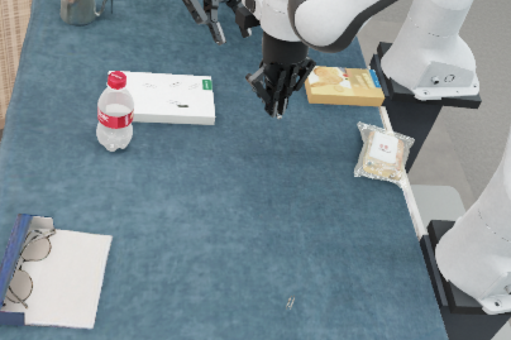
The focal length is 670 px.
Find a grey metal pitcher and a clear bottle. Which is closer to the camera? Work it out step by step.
Grey metal pitcher: at (82, 10), depth ≈ 135.0 cm
Clear bottle: at (115, 125), depth ≈ 110.4 cm
Compare the depths: 110.4 < 135.0
Closer to the camera: clear bottle
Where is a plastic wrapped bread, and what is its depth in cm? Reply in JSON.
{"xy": [392, 149], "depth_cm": 126.8}
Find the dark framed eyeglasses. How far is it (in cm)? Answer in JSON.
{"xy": [23, 291], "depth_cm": 94.3}
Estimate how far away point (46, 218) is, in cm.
100.1
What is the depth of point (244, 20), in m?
1.04
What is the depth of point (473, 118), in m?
2.63
